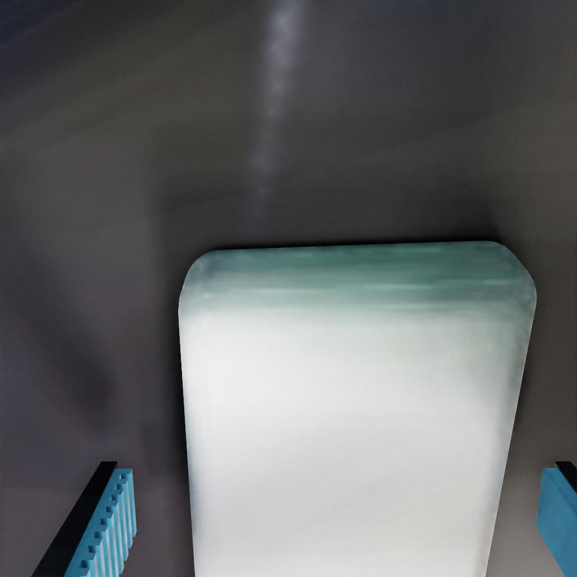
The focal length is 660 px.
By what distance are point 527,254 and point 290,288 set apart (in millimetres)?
57

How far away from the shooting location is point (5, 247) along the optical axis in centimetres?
13.9

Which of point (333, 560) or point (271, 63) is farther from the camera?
point (333, 560)

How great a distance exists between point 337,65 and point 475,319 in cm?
5.5

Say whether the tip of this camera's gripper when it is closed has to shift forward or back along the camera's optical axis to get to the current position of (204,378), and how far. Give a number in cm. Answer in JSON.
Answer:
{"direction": "back", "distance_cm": 2.2}

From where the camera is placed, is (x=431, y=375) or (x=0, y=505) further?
(x=0, y=505)

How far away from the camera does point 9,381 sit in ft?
0.506

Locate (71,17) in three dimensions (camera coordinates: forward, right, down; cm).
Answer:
(12.3, -4.1, -5.1)

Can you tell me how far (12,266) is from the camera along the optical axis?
14.1 cm

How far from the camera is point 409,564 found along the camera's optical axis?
0.486ft

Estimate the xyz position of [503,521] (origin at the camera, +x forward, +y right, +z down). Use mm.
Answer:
(178, 58, 63)

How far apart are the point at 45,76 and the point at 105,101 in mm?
12

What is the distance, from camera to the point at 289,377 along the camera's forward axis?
126mm

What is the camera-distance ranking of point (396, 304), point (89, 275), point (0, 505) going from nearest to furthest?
1. point (396, 304)
2. point (89, 275)
3. point (0, 505)

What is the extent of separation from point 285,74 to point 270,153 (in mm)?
16

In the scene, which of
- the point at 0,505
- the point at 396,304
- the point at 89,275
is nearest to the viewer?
the point at 396,304

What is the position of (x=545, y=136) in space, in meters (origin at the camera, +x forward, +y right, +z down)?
(0.134, 0.052, -0.031)

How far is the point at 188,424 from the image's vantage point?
135 mm

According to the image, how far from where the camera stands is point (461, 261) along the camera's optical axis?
0.128 meters

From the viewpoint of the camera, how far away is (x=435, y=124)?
0.132m

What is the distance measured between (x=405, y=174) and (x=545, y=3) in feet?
0.133

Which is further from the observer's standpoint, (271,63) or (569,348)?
(569,348)

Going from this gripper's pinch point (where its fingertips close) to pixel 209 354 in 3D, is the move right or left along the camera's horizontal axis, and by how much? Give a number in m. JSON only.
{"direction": "left", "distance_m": 0.026}

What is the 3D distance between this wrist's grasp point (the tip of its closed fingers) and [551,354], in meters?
0.061

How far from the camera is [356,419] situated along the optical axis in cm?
13.1

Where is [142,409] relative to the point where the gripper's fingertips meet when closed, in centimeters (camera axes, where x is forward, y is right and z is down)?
(1.1, -4.6, -1.8)

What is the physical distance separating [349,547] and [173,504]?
0.052 m
